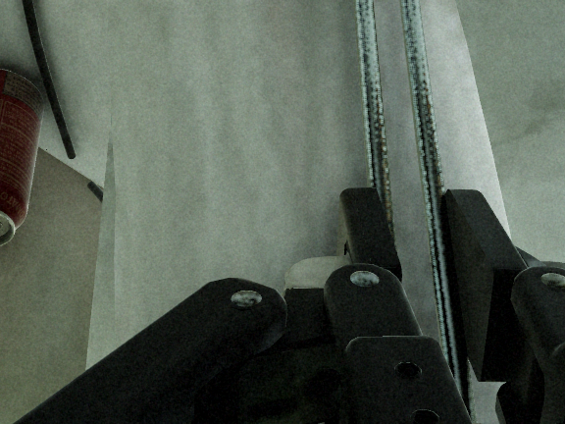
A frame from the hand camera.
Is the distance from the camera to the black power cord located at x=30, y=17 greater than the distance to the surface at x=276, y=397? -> yep
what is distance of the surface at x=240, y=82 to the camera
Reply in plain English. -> From the lens, the surface at x=240, y=82 is about 19.7 cm away.
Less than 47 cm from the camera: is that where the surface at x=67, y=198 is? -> nope
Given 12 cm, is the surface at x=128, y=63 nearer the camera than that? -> nope
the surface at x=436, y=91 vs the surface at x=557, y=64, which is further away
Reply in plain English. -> Of the two, the surface at x=436, y=91 and the surface at x=557, y=64, the farther is the surface at x=557, y=64.
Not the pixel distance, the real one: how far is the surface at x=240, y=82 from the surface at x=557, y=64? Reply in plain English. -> A string stretched from the surface at x=240, y=82 to the surface at x=557, y=64 would measure 21.7 cm.
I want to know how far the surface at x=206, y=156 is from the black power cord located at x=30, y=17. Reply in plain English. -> The actual distance between the surface at x=206, y=156 and the black power cord located at x=30, y=17 is close to 41.0 cm.
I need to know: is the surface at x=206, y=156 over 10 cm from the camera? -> yep
